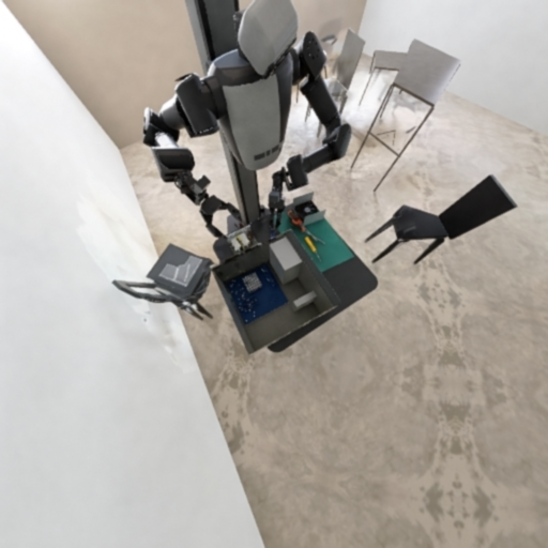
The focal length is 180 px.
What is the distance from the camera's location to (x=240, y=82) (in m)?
0.555

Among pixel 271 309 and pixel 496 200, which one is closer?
pixel 271 309

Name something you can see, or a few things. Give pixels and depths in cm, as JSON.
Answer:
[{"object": "black chair", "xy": [455, 216], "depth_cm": 136.8}, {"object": "dark grey computer case", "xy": [272, 275], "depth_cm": 97.1}, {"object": "dark grey side panel", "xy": [181, 274], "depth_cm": 130.4}]

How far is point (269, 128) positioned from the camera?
69.9 cm

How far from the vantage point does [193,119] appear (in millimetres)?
581

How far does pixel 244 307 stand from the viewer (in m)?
0.906

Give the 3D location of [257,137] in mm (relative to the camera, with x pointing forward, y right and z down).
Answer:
(701, -65, -533)

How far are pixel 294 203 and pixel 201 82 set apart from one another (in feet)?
2.249

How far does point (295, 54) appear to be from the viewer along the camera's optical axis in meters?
0.635

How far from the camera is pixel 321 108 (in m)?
0.768

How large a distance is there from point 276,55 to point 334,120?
428mm

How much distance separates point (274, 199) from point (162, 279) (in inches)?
40.27

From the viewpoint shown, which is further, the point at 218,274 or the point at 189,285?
the point at 189,285

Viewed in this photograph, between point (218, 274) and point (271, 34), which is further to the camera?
point (218, 274)

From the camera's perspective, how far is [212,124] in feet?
1.969

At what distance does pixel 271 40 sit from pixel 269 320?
92.9cm

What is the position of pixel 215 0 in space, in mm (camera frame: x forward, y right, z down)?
(547, -178, -833)

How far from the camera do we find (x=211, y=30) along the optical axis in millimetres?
586
